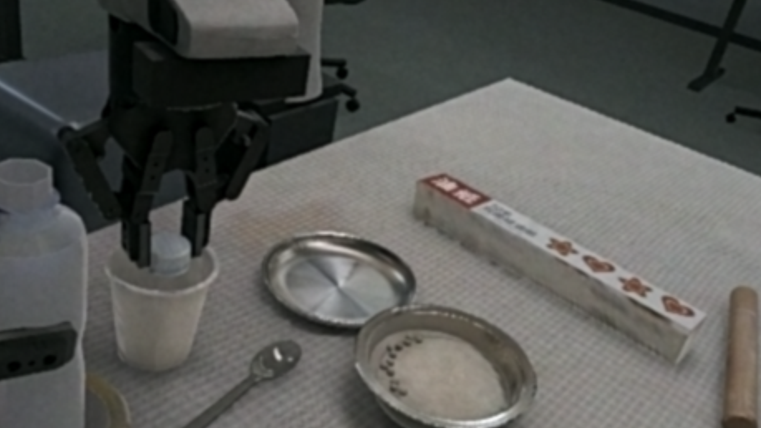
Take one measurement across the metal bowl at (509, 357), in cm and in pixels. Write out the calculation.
Actual size ≈ 13.3 cm
Opposite edges: (359, 331), (522, 412)
Apparent size = √((522 − 359)² + (412 − 331)²) = 182 px
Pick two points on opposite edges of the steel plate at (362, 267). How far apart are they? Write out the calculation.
Actual size ≈ 13.9 cm
Opposite edges: (264, 279), (417, 279)
Apparent size = 417 − 264 = 153 px
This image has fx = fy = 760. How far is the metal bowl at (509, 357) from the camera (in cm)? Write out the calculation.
Depth = focal length × actual size ÷ apparent size = 760 × 13.3 ÷ 182 = 55.5 cm
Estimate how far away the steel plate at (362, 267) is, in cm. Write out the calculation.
Depth = focal length × actual size ÷ apparent size = 760 × 13.9 ÷ 153 = 69.0 cm
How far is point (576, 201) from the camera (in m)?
0.937
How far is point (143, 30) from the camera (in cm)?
41.0
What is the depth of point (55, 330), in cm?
36.0
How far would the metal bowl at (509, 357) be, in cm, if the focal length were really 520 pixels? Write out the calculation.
Depth = focal length × actual size ÷ apparent size = 520 × 13.3 ÷ 182 = 38.0 cm
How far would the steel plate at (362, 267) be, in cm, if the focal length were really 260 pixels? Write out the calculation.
Depth = focal length × actual size ÷ apparent size = 260 × 13.9 ÷ 153 = 23.6 cm
